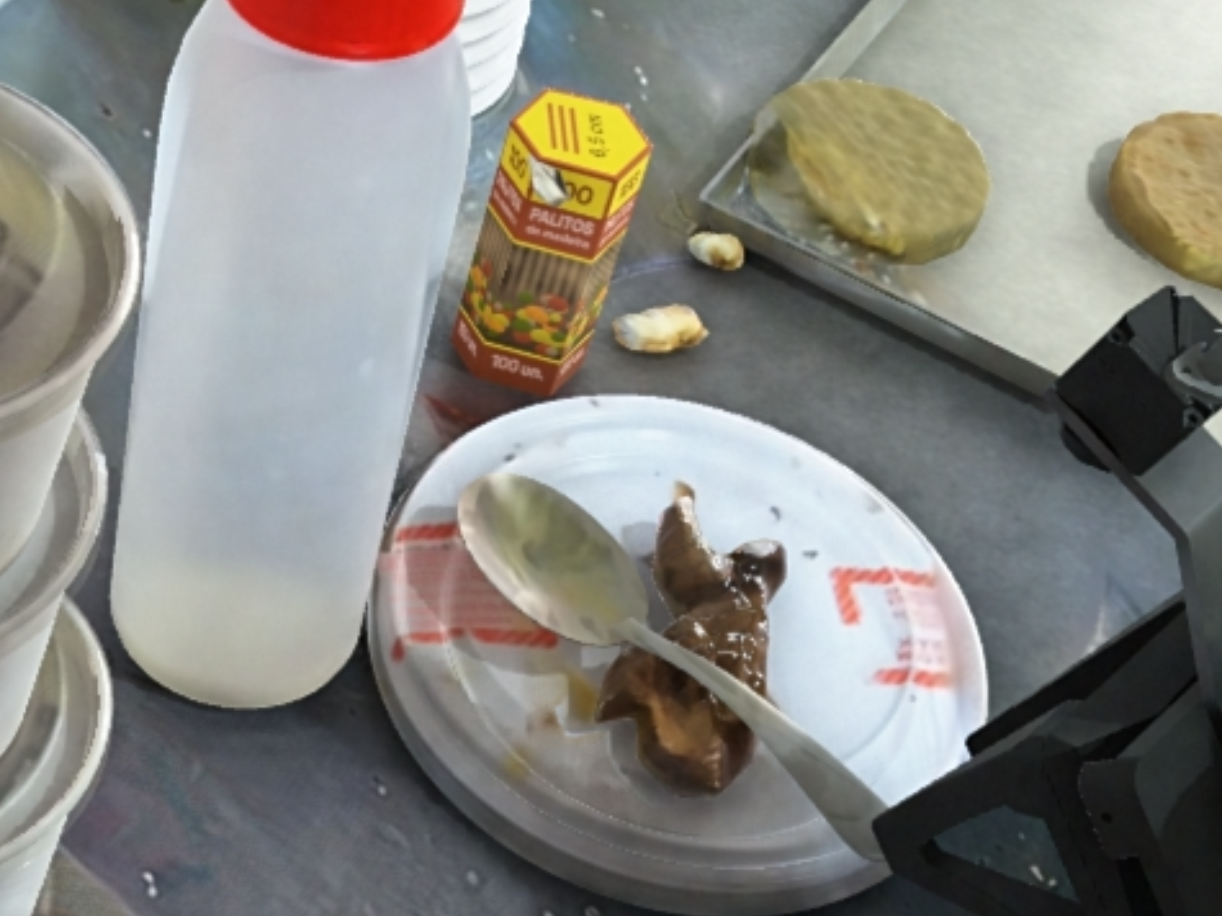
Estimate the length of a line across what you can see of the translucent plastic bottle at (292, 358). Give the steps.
Physical size ≈ 6.5 cm
Opposite edges: (139, 332), (418, 380)
Apparent size = √((418 − 139)² + (380 − 332)²) = 283 px
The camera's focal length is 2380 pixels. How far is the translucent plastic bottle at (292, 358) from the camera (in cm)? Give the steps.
Depth = focal length × physical size / apparent size = 2380 × 6.5 / 283 = 54.7 cm
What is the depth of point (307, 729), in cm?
61.5
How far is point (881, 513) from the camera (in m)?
0.678
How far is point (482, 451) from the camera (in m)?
0.673
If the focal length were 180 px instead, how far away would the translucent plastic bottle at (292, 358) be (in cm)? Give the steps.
Depth = focal length × physical size / apparent size = 180 × 6.5 / 283 = 4.1 cm
